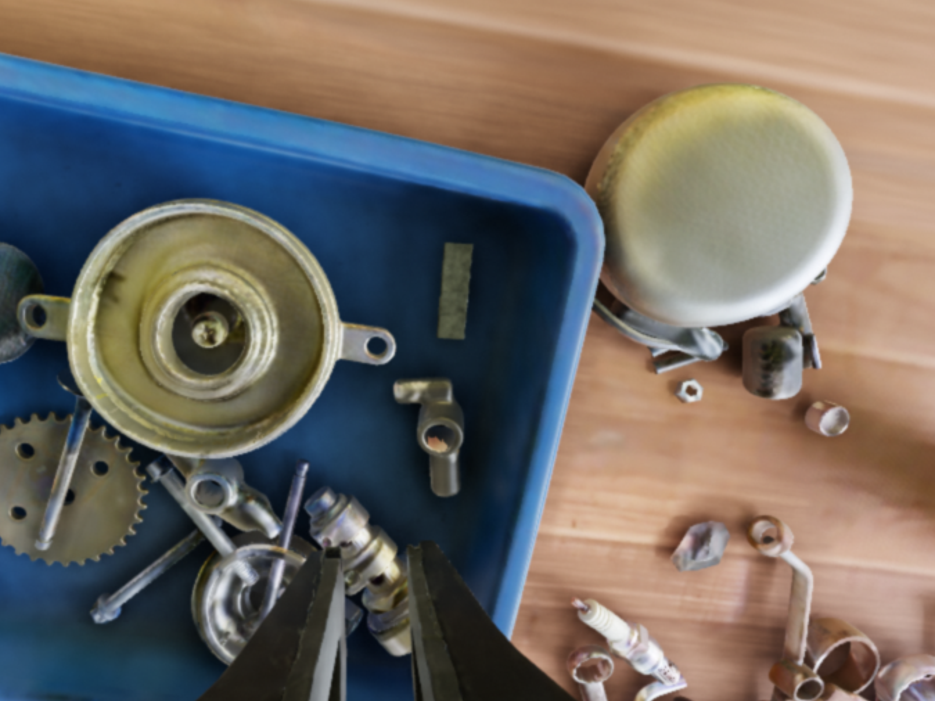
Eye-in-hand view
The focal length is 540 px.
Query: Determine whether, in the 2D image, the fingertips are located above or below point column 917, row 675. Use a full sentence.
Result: The fingertips appear above point column 917, row 675 in the 2D image.
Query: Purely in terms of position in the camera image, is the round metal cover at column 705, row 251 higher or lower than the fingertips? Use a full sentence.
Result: The round metal cover at column 705, row 251 is higher in the camera image.
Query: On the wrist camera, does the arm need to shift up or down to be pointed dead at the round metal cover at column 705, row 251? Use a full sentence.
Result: In this camera frame, the fingers aim at the round metal cover at column 705, row 251 once they move up.
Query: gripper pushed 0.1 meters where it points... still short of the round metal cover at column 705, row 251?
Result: no
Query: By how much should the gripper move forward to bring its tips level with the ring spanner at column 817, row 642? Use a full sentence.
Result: Depth-wise, along the approach, the ring spanner at column 817, row 642 lies in front of the fingers by 0.069 meters.
